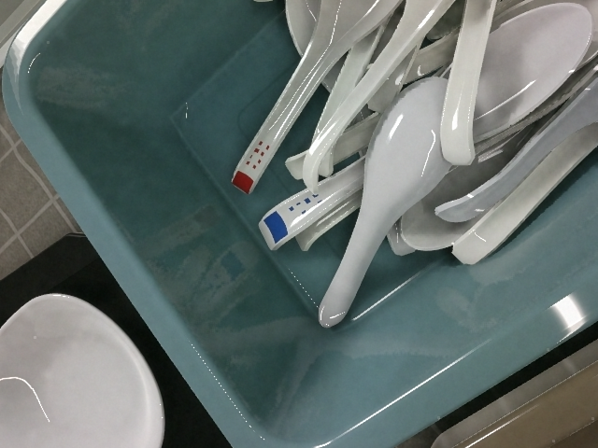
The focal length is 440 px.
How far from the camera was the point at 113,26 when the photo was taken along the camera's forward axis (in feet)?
0.659

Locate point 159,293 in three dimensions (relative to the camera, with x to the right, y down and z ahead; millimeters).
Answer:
(-57, 28, 179)

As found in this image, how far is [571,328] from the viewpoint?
0.143 metres

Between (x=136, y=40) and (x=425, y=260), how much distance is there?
7.24 inches

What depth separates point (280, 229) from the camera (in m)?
0.241

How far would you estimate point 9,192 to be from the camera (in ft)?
1.000

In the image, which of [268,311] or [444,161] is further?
[268,311]

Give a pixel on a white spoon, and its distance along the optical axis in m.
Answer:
[419, 161], 0.195 m

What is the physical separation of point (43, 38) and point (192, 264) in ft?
0.379

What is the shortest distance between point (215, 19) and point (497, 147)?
160 millimetres

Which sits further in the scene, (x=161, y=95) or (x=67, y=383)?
(x=67, y=383)

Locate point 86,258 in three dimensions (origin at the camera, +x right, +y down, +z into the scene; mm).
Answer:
(-126, 20, 261)

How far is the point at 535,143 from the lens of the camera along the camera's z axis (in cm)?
19.1

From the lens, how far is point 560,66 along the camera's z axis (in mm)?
180

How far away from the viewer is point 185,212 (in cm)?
22.4

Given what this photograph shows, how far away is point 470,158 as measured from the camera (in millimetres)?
184

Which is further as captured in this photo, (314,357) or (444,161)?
(314,357)

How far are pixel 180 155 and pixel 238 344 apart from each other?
0.119 meters
